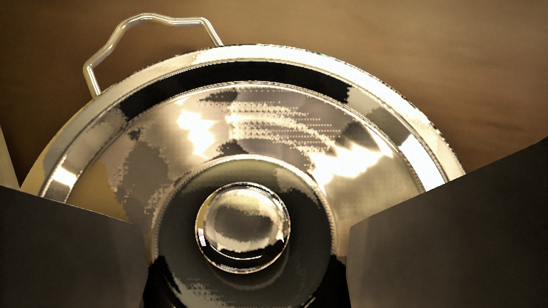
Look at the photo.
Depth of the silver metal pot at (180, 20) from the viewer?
13.7 cm
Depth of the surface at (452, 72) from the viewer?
15.9 cm
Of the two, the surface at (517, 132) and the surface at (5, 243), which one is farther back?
The surface at (517, 132)
